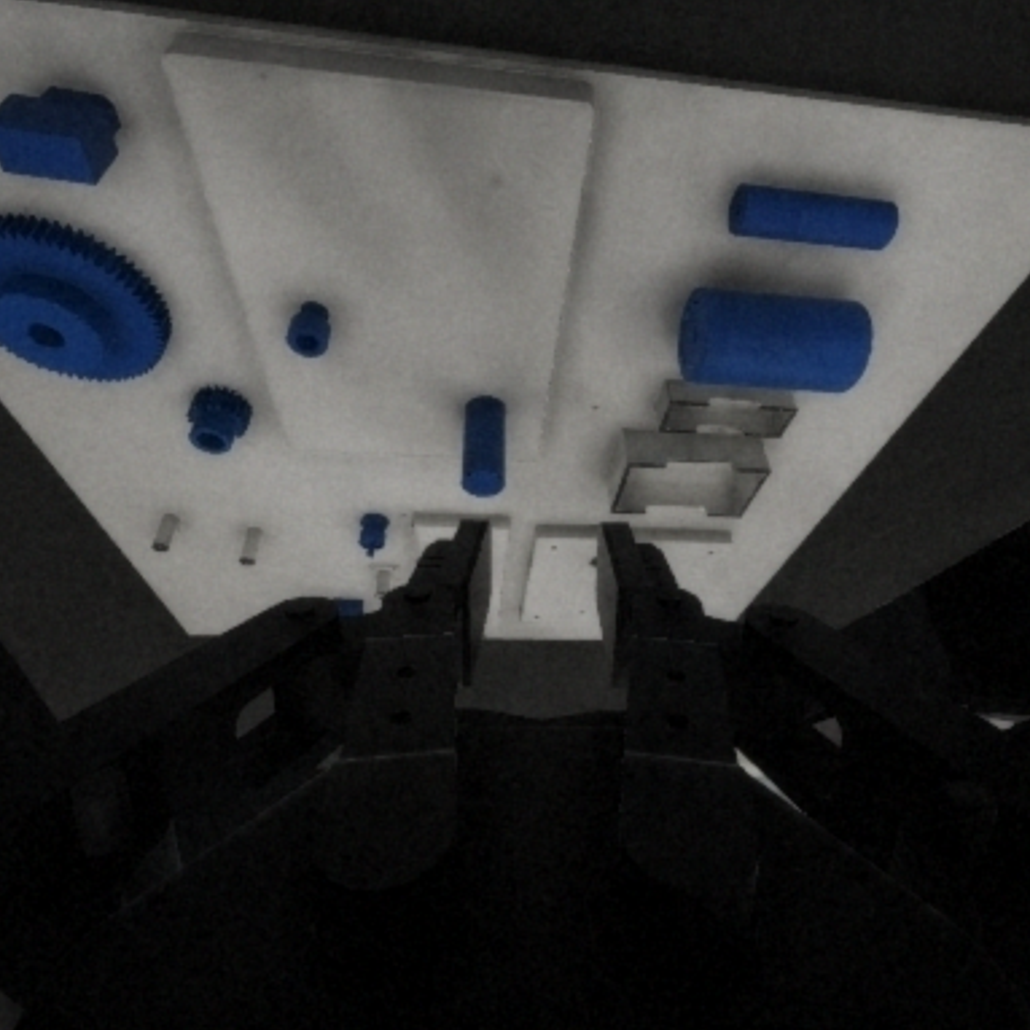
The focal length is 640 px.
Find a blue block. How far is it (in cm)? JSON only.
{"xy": [84, 125], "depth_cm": 15.9}
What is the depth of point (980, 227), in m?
0.215
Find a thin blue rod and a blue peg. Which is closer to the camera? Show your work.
Thin blue rod: pixel (783, 221), depth ≈ 19.4 cm
Blue peg: pixel (490, 410), depth ≈ 24.7 cm
Comparison: 19.4 < 24.7
Answer: thin blue rod
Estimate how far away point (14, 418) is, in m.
0.278
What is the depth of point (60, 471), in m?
0.299
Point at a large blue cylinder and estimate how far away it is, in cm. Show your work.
Location: (767, 345)
Edges: (678, 333), (870, 347)
Apparent size = sqrt((870 - 678)^2 + (347 - 333)^2) = 193 px
Real size ≈ 6.5 cm
Depth = focal length * real size / apparent size = 640 * 6.5 / 193 = 21.6 cm
